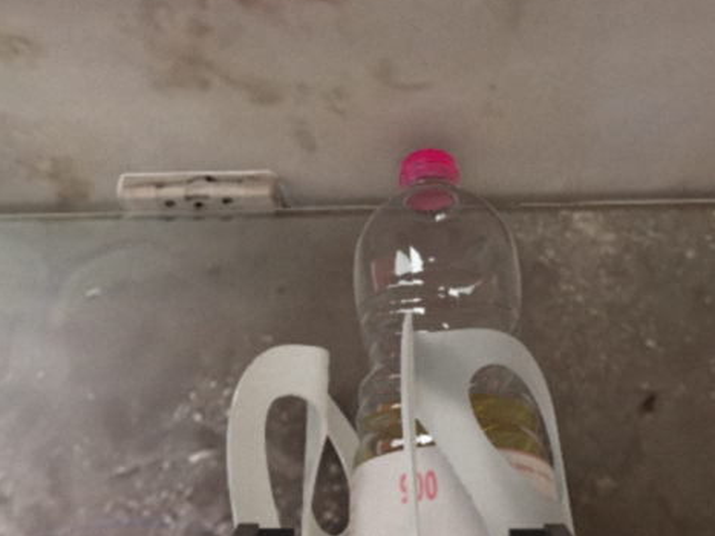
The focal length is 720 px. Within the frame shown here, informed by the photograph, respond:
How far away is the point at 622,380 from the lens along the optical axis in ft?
1.084

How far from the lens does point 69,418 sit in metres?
0.324

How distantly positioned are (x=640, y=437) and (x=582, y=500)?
0.039 metres

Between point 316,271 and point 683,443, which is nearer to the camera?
point 683,443

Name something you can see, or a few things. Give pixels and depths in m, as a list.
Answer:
- white wall socket (169, 187): 0.366 m

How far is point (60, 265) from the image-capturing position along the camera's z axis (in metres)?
0.360

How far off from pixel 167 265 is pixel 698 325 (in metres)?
0.258

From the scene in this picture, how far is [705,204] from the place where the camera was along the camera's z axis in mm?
376

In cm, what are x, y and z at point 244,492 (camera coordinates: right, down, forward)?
(-3.3, 6.5, 21.5)

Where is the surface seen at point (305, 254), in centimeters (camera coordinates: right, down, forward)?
(-2.6, -0.7, 36.3)

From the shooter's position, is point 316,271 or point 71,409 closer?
point 71,409

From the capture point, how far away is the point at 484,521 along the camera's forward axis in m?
0.217

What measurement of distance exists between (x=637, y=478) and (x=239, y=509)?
0.598 feet

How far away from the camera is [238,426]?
0.224m

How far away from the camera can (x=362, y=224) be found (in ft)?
1.218

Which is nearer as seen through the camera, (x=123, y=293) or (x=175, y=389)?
(x=175, y=389)

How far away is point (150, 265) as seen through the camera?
360 millimetres

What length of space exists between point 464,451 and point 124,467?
6.30 inches
